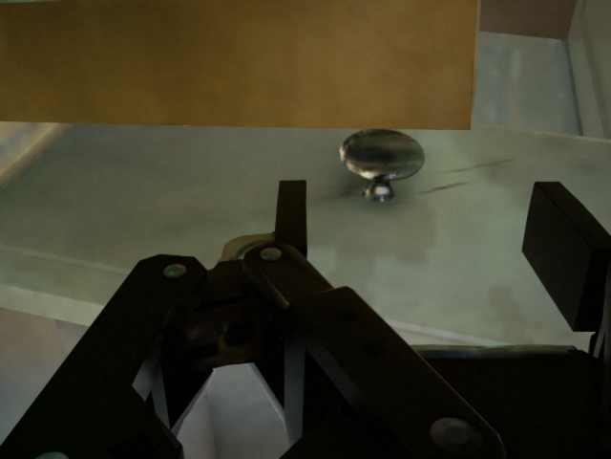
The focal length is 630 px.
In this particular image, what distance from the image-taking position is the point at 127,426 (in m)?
0.082

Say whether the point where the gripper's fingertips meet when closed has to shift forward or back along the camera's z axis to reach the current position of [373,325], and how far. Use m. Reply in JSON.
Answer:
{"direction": "back", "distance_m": 0.079}

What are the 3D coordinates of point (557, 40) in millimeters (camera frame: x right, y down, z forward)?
(334, -250, 831)

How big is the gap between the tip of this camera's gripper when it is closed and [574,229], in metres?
0.045

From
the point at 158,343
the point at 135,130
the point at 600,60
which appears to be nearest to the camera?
the point at 158,343

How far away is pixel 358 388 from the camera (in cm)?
8.5

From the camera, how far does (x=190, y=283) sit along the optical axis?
114 millimetres

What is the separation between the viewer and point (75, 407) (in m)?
0.085

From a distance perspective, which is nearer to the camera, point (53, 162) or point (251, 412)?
point (53, 162)

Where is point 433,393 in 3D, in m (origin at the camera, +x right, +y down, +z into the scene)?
(0.017, 0.022, 0.082)

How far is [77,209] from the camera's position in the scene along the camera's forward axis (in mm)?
227

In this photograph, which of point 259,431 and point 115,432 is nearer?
point 115,432

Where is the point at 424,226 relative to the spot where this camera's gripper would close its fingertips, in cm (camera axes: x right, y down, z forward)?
(1.2, 0.5, 4.7)

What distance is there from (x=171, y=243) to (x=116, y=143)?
0.072 metres

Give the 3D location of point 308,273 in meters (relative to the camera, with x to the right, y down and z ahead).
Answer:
(0.001, 0.008, 0.117)

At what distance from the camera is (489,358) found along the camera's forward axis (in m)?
0.101

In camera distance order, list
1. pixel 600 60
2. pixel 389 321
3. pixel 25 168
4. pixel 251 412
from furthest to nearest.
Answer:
pixel 600 60 → pixel 251 412 → pixel 25 168 → pixel 389 321

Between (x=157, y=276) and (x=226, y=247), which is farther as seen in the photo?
(x=226, y=247)

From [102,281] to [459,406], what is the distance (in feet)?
0.486

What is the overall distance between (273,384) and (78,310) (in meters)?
0.103

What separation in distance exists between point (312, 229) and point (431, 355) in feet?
0.397

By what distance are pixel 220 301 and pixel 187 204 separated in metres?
0.114

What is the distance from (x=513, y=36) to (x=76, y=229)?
756 mm

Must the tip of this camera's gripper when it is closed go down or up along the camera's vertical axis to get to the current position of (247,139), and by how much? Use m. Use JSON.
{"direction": "up", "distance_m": 0.032}

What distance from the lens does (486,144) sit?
265 millimetres

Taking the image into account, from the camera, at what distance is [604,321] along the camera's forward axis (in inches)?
4.28

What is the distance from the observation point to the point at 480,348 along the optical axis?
10.2 centimetres
